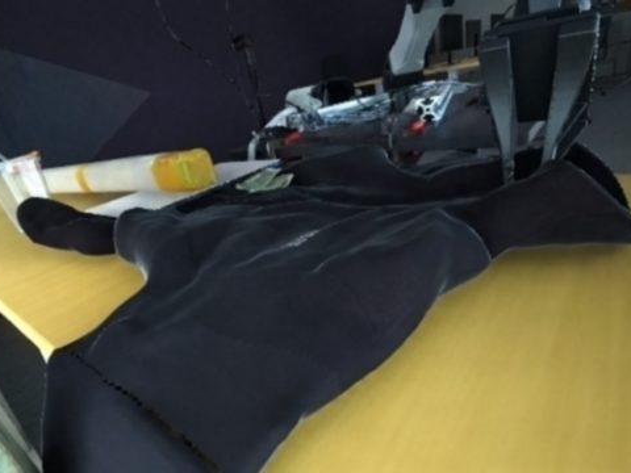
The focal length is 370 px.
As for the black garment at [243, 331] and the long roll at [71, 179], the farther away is the long roll.
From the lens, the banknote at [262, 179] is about 0.581 m away.
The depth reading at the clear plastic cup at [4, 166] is 0.563 m.
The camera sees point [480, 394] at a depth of 0.175 m.
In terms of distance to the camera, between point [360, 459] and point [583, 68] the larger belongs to point [583, 68].
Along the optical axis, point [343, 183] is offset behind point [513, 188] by 0.266 m.
